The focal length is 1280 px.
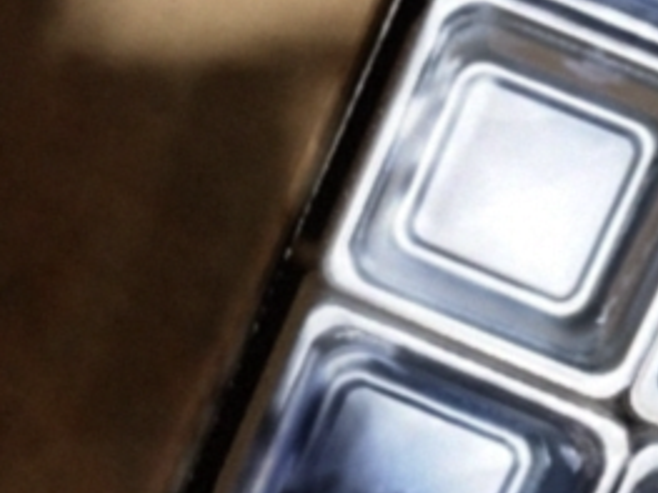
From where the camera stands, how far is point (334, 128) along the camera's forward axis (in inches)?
10.16

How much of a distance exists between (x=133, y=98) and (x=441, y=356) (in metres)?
0.143

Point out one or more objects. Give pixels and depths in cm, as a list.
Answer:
- clear tray (539, 233): 43.3 cm

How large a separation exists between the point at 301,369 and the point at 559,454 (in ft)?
0.283

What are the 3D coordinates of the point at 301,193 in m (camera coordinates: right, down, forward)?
(-0.006, -0.010, 0.259)

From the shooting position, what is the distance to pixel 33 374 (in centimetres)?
29.1

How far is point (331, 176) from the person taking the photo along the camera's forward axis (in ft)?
1.770

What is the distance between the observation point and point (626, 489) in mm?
385

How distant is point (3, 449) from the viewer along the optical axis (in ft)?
0.961

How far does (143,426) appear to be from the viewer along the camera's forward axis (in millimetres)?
270

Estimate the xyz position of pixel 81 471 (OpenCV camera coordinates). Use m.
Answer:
(-0.055, 0.050, 0.278)

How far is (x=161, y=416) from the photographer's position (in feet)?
0.877

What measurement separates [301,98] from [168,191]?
3.8 centimetres

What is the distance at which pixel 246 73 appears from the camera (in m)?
0.266

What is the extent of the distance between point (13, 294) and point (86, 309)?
0.025m
